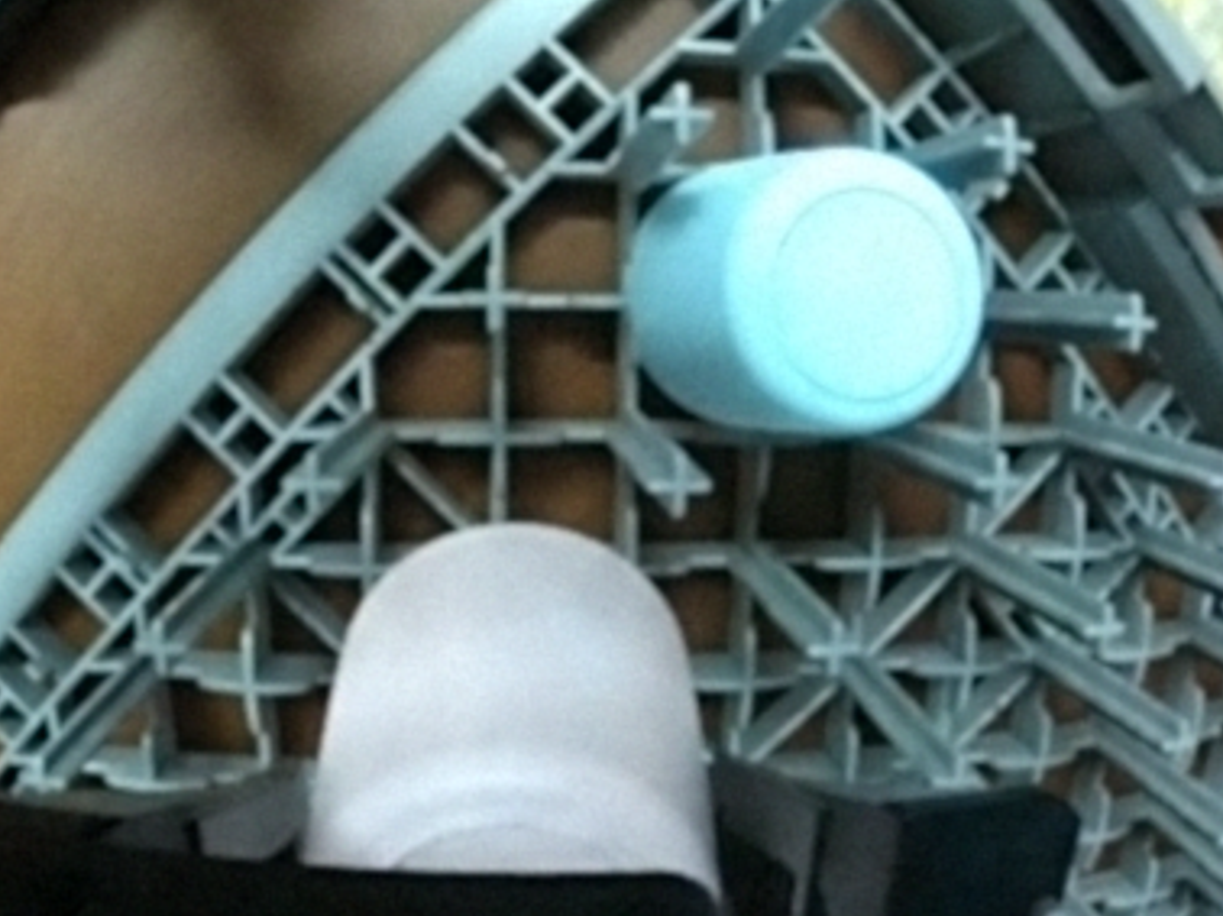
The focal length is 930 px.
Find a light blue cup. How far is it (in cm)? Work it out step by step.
Position in the image: (736, 305)
Edges: (804, 152), (804, 430)
Size in pixels = 430 - 152 = 278 px
Real size ≈ 5.5 cm
Depth = focal length · real size / size in pixels = 930 · 5.5 / 278 = 18.4 cm
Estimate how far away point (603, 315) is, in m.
0.275
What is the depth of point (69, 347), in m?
0.275
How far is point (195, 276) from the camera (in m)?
0.272
